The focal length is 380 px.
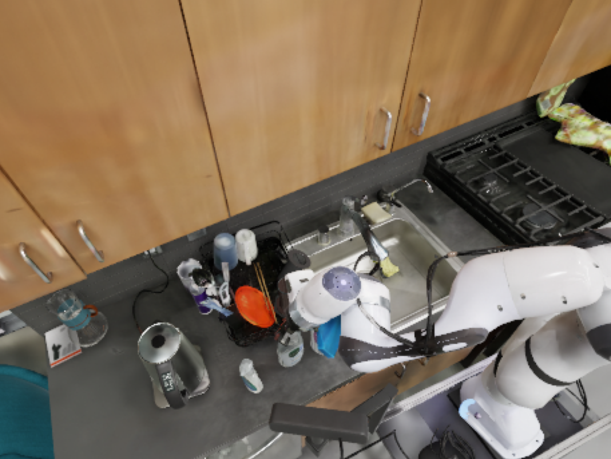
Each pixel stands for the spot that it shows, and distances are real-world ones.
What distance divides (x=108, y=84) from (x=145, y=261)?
0.805 metres

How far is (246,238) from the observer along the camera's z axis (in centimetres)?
130.8

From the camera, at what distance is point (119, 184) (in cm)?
68.0

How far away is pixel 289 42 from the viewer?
2.221 feet

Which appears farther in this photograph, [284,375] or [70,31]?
[284,375]

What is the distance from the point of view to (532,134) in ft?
5.705

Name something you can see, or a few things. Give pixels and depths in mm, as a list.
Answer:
- glass jug [82, 317]: 1114 mm
- oven mitt [576, 129]: 1701 mm

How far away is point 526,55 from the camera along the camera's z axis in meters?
1.044

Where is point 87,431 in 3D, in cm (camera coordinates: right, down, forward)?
(-63.9, 59.2, 102.6)

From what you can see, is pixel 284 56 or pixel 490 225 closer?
pixel 284 56

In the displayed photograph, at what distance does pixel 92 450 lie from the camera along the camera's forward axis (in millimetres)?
996

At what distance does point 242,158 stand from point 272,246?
0.692 m

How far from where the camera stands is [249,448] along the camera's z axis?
1.171 metres

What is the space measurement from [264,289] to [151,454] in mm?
598

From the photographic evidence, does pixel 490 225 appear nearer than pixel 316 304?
No

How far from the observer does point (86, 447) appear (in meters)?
0.999

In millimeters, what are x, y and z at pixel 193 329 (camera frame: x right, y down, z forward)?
(-384, 341, 1242)

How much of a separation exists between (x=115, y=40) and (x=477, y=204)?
4.468ft
